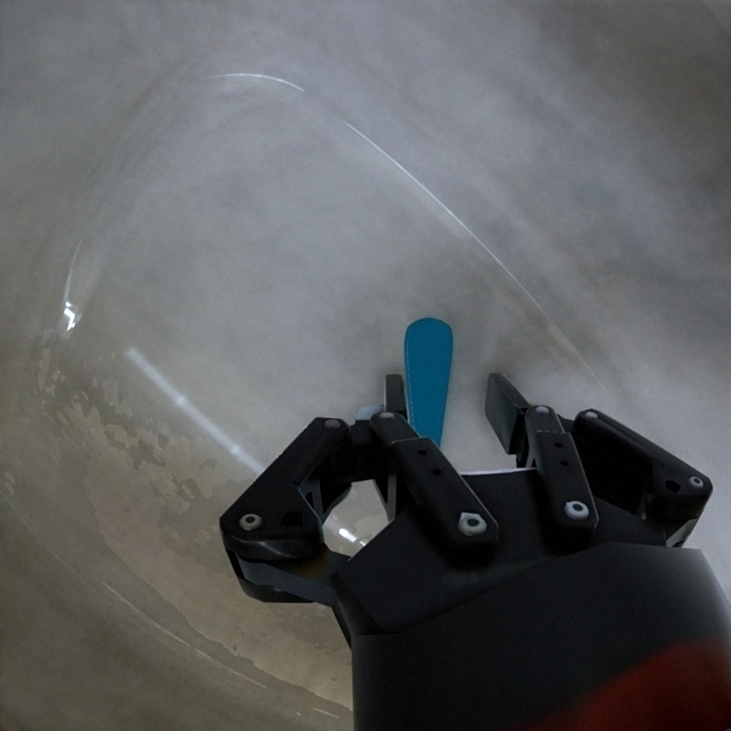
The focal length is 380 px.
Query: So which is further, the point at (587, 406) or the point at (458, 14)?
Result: point at (587, 406)
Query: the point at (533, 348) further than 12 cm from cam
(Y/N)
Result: Y
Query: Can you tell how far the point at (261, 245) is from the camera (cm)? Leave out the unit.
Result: 17.1
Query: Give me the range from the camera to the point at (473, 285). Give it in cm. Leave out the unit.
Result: 17.6
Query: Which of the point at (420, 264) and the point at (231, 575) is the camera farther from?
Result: point at (231, 575)
